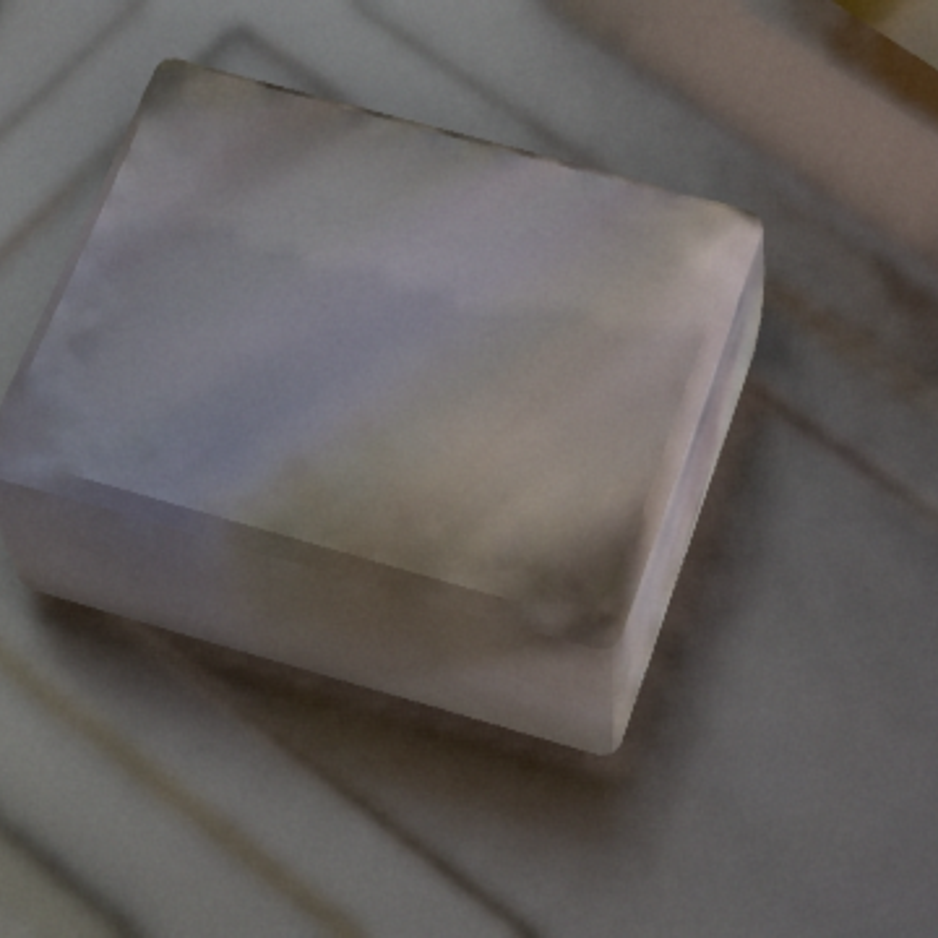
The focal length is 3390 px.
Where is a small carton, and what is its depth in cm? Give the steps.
Position in the image: (303, 373)
Endpoints: (50, 301), (705, 491)
Size in pixels = √((705 − 50)² + (491 − 301)²) = 682 px
True size ≈ 9.9 cm
Distance from the camera = focal length × true size ÷ size in pixels = 3390 × 9.9 ÷ 682 = 49.2 cm
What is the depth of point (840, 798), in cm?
50.5
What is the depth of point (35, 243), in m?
0.549
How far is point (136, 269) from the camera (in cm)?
49.6
